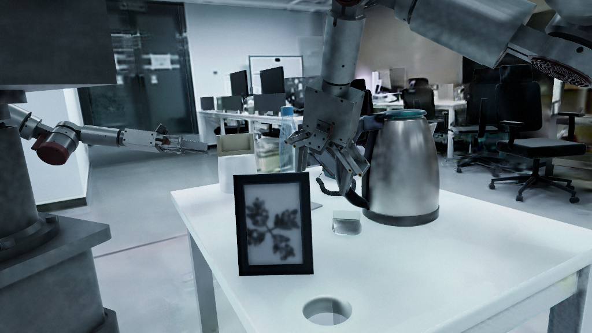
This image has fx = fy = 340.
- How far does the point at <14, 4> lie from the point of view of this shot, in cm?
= 24.1
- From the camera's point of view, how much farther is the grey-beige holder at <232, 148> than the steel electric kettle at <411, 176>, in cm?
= 32.9
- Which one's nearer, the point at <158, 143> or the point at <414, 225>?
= point at <414, 225>
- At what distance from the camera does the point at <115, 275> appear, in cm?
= 211.0
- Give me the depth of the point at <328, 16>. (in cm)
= 44.2
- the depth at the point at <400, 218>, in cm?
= 65.6
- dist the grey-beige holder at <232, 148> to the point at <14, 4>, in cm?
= 73.0
